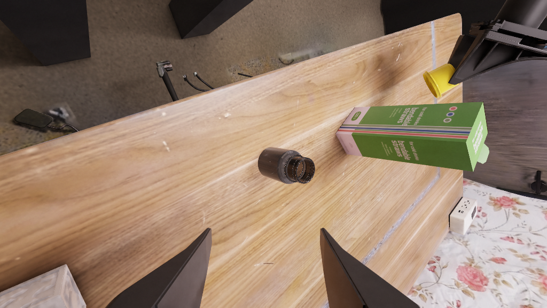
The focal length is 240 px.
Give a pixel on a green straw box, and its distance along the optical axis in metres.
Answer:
[402,127], 0.361 metres

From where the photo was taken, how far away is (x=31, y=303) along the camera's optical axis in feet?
0.61

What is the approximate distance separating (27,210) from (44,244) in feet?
0.12

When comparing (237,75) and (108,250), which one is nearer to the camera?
(108,250)

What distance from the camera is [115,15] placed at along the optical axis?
927mm

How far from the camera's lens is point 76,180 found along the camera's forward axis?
0.23m

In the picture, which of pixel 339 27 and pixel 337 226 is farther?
pixel 339 27

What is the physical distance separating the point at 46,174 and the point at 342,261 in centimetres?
26.1

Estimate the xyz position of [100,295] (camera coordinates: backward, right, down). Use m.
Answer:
(-0.252, -0.183, 0.149)

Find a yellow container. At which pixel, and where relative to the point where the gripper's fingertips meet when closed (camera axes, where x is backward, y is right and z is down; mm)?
(437, 83), offset (-258, 296, -182)

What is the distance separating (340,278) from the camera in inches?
4.73

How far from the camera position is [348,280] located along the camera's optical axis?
4.33 inches

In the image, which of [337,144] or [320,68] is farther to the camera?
[337,144]

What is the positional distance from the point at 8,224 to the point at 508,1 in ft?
2.23

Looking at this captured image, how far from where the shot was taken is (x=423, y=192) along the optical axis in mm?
717

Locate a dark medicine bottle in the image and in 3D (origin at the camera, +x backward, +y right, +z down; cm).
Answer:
(275, 161), at (-31.2, 0.3, 1.0)

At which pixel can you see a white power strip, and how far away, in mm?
(469,206), 882 mm

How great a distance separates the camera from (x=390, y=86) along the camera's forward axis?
1.779 ft

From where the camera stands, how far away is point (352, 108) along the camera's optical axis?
46.9 cm

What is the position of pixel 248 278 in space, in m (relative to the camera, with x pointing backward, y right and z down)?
(-0.365, -0.039, 0.191)

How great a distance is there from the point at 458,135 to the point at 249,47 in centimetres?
118.1
